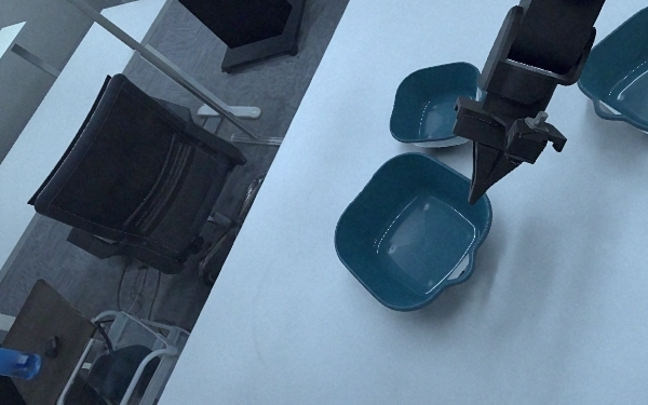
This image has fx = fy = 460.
the point at column 645, row 147 vs the white trolley @ column 49, row 380 closest: the point at column 645, row 147
the office chair @ column 110, row 166 distance from lens: 135.0 centimeters
depth order the water bottle @ column 7, row 366 vs the point at column 633, row 350 - farther: the water bottle @ column 7, row 366
the point at column 258, row 266 depth from viewpoint: 91.4 centimeters
spatial distance the point at column 645, row 147 to the white trolley @ column 49, row 380: 156.8 centimeters
